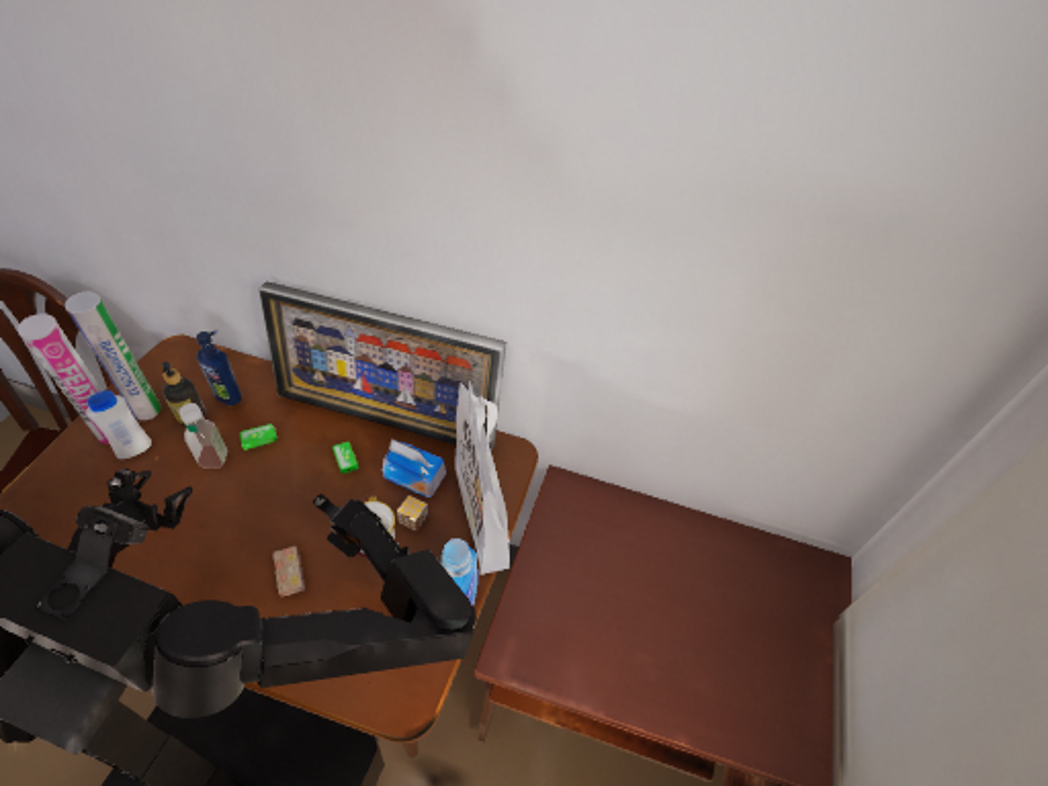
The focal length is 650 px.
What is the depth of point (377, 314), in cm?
154.6
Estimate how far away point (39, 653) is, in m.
0.964
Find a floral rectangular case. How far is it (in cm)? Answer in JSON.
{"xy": [287, 561], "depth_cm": 147.6}
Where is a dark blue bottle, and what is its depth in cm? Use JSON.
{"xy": [217, 383], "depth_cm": 170.2}
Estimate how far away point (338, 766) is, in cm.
169.1
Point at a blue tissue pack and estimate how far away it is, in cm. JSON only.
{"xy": [406, 467], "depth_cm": 159.9}
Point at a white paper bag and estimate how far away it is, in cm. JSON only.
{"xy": [490, 545], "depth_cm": 142.8}
